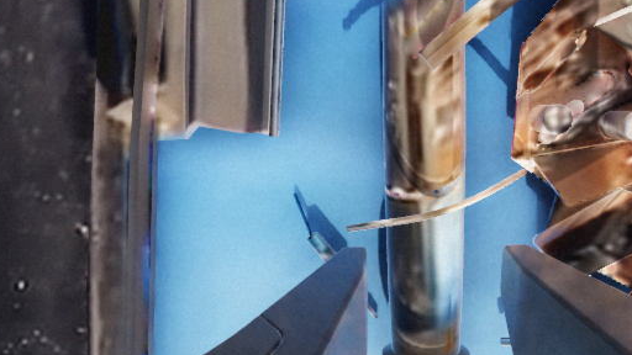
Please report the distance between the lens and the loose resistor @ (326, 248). The distance from the camera to the loose resistor @ (326, 248) is 13.8 centimeters.
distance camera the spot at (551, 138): The camera's distance to the spot at (551, 138) comes out to 12.4 centimeters.
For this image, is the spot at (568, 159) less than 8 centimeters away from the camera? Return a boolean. false
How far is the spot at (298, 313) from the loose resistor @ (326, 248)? The actual distance between the spot at (298, 313) and the loose resistor @ (326, 248) is close to 6.2 centimeters.
